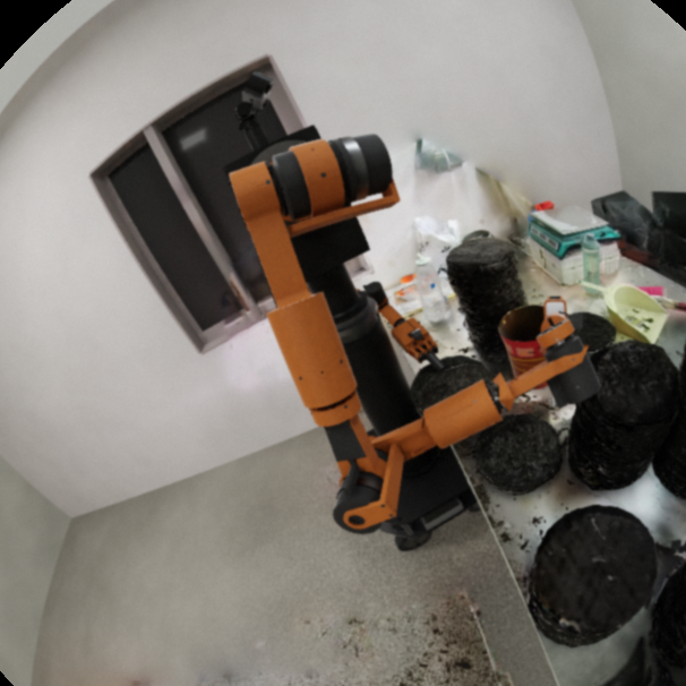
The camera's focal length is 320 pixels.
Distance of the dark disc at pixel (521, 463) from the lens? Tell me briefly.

About 61.3 centimeters.

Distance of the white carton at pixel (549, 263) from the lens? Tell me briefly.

About 115.6 centimeters.

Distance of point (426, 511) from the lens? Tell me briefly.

About 91.1 centimeters.

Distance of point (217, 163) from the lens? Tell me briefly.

About 134.6 centimeters.

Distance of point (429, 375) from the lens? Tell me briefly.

About 85.0 centimeters.

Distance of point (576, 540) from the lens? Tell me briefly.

About 32.6 centimeters.

